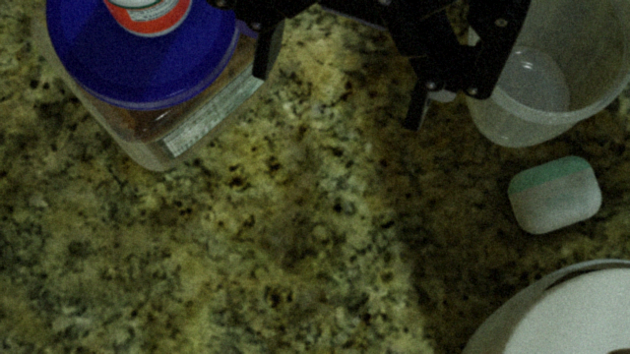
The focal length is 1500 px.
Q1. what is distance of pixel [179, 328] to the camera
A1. ~102.6 cm

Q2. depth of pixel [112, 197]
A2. ~103.9 cm

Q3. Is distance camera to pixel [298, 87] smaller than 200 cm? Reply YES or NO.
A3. YES

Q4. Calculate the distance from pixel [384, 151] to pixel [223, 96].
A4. ~14.3 cm

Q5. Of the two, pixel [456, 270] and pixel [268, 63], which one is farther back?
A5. pixel [456, 270]

